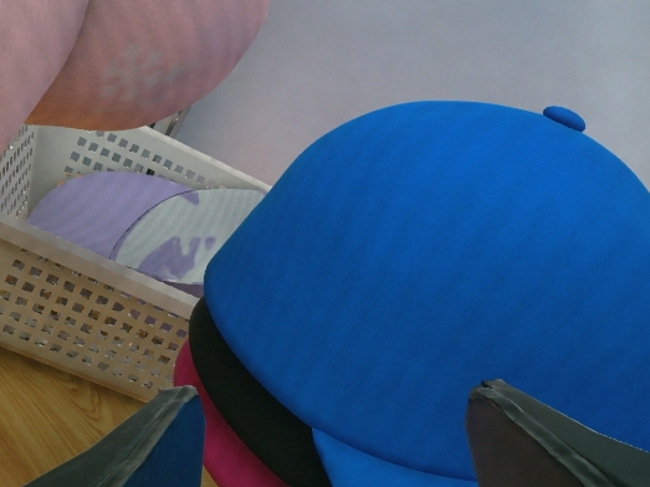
How far is the light pink hat at (x=83, y=46) from where the picture was taken? Reply in plain English. I'd say 26.4 cm.
Find the distance between the point at (x=578, y=332) and the camera. Reply in plain English. It's roughly 21.5 cm from the lens.
Range to the point at (x=435, y=399)? Reply in plain English. Somewhere near 21.4 cm.
How far apart are the light pink hat at (x=83, y=46) and the point at (x=100, y=95) in real space, point to point? Reply in plain English. I get 2.6 cm.
What's the range from the camera to the point at (x=124, y=406)? Reply in plain English. That's 51.1 cm.
Tell me how far into the scene the point at (x=467, y=173) sits, measured from the camera. Reply in plain English. Looks like 23.0 cm.
Is it the point at (x=221, y=173) or the point at (x=100, y=95) that's farther from the camera? Reply in plain English. My answer is the point at (x=221, y=173).
